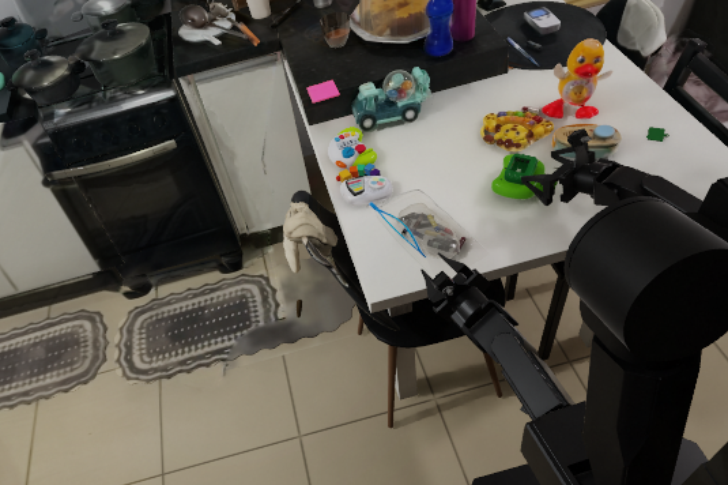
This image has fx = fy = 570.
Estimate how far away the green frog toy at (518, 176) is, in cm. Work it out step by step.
Actual span ≈ 10.7 cm
Endpoints: (509, 197), (529, 155)
Span in pixels = √((529 - 509)² + (197 - 155)²) = 47 px
Distance from the camera = focal length × actual span / span in pixels = 570 × 10.7 / 47 = 129.8 cm
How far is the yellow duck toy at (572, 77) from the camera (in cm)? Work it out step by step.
Actual span ≈ 10.2 cm
Endpoints: (553, 71), (595, 86)
Span in pixels = √((595 - 553)² + (86 - 71)²) = 45 px
Distance from the camera = focal length × actual span / span in pixels = 570 × 10.2 / 45 = 129.2 cm
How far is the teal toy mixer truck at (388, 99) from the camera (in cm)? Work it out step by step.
Actual span ≈ 20.5 cm
Endpoints: (352, 108), (429, 90)
Span in pixels = √((429 - 352)² + (108 - 90)²) = 79 px
Distance from the camera = focal length × actual span / span in pixels = 570 × 20.5 / 79 = 147.9 cm
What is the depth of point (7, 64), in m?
1.854
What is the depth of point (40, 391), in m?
2.105
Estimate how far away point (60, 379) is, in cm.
212.5
